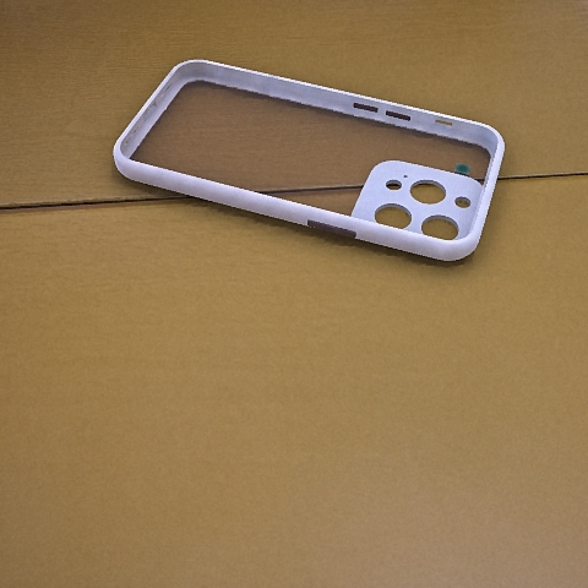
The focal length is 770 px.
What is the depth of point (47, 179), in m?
0.311
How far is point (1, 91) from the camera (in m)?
0.345
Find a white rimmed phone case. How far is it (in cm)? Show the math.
Location: (191, 141)
Edge pixels: (139, 111), (490, 198)
Size in the image = sqrt((490 - 139)^2 + (198 - 111)^2) = 362 px
Actual size: about 15.4 cm
Depth = focal length * actual size / size in the image = 770 * 15.4 / 362 = 32.8 cm
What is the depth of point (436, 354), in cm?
26.5
